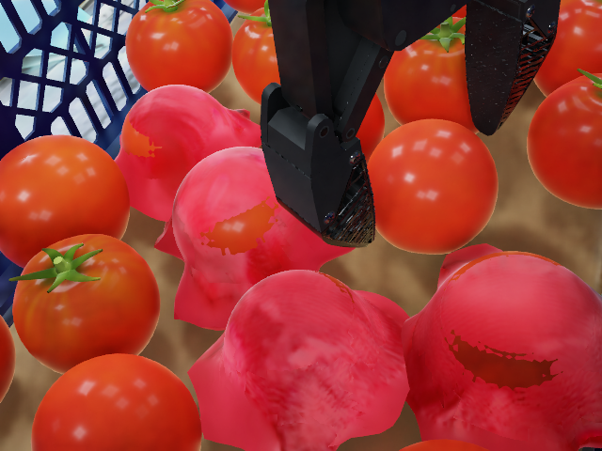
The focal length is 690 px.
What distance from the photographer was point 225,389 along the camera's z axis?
26.6cm

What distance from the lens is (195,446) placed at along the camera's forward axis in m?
0.254

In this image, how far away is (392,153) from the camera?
0.299m

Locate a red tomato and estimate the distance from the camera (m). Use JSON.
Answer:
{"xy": [423, 188], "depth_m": 0.288}

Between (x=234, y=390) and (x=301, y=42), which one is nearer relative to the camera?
(x=301, y=42)

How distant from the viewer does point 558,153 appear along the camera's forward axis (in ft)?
0.973

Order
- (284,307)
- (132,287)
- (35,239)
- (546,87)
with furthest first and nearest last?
(546,87) → (35,239) → (132,287) → (284,307)

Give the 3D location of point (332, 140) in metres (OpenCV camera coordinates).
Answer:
(0.010, -0.027, 0.222)

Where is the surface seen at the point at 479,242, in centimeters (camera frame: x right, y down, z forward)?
(8.5, 0.8, 32.8)

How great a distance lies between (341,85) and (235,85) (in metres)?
0.241

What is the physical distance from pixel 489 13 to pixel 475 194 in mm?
73

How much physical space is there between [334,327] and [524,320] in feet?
0.218

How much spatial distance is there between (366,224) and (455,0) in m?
0.100

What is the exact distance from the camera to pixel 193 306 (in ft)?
1.006

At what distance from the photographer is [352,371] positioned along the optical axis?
25.3 centimetres

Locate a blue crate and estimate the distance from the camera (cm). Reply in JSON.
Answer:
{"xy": [41, 31], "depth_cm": 36.8}

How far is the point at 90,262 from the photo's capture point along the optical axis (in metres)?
0.285

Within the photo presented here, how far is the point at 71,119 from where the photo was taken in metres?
0.400

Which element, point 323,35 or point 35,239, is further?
point 35,239
